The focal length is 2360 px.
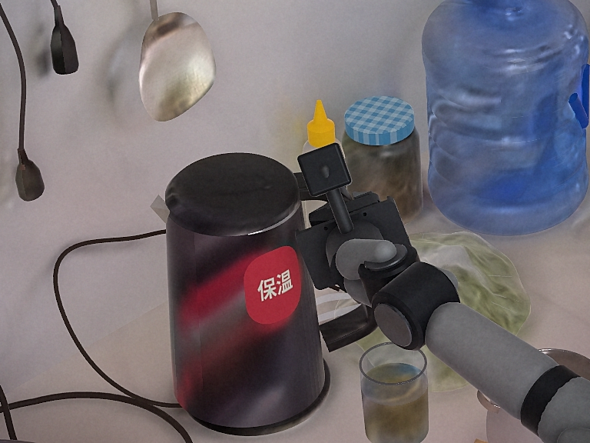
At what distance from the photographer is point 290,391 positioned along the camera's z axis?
236.7cm

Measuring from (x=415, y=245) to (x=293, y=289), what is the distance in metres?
0.261

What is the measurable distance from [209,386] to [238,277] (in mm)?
137

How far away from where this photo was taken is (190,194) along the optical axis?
2.296 meters

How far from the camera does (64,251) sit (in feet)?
8.026

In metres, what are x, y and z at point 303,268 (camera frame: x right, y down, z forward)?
(0.008, 0.046, 2.327)

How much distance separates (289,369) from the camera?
2.354 metres

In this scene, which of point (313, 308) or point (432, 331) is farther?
point (313, 308)

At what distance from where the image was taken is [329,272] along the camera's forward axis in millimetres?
2292

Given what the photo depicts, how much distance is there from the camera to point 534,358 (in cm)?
205.4

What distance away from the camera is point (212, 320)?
2.313 meters

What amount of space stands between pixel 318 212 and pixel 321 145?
1.032 feet

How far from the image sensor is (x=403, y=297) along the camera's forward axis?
2104mm

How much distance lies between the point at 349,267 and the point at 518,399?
0.803ft

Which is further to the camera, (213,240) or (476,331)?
(213,240)

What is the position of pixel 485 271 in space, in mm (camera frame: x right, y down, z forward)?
(205, 53, 2537)
